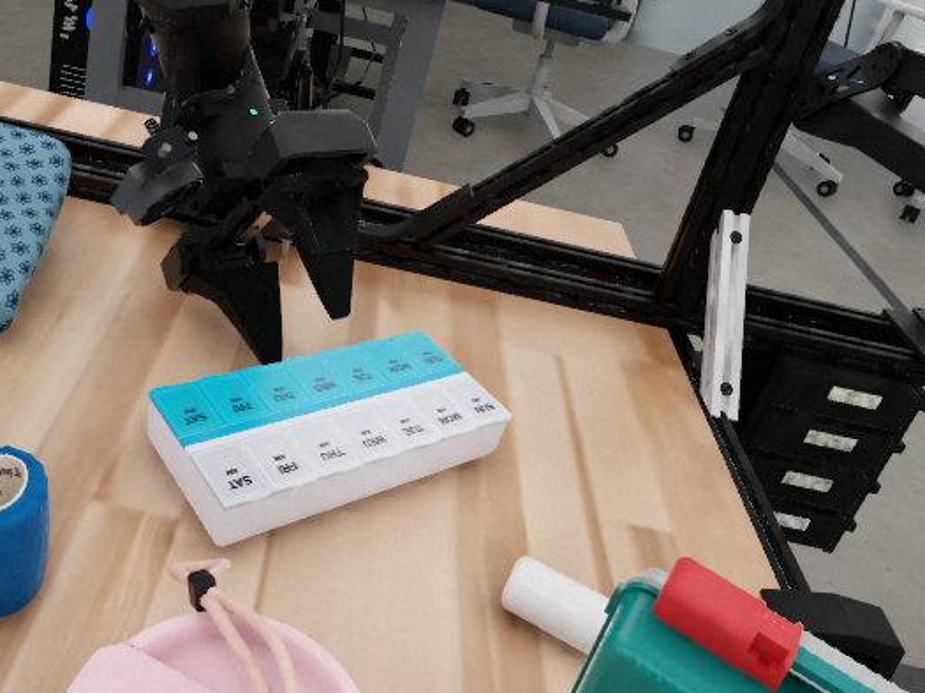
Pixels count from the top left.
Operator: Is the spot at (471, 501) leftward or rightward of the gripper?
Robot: right
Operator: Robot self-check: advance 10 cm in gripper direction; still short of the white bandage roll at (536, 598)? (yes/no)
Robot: yes
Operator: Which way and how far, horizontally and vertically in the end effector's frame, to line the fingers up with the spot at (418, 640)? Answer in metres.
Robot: right by 0.02 m; down by 0.24 m
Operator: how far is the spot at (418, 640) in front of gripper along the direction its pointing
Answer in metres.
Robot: ~0.29 m
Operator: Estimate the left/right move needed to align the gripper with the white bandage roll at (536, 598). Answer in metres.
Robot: right by 0.07 m
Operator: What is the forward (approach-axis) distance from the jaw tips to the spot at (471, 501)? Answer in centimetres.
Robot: ~38 cm
